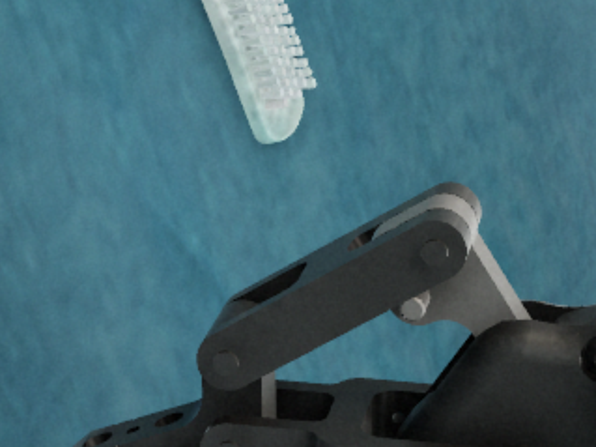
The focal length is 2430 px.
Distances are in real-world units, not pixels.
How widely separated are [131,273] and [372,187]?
165 millimetres

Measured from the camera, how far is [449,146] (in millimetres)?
955

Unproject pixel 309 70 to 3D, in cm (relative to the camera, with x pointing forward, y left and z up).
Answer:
(84.4, -0.4, 5.3)

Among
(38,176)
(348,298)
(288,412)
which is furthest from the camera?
(38,176)

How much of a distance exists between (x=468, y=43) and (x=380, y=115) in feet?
0.29

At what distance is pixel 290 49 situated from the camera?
0.83 metres

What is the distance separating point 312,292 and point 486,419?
41mm

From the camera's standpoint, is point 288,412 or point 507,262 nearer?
point 288,412

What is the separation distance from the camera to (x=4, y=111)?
71.4cm

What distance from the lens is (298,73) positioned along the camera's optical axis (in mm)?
838

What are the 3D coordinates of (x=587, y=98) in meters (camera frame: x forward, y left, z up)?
(1.077, -0.128, 0.055)

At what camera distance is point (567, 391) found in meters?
0.46

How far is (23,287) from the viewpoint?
0.71 metres

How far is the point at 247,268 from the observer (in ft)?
2.67

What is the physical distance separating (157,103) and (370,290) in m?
0.33

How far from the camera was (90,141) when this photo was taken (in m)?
0.75

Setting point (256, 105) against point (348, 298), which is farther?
point (256, 105)
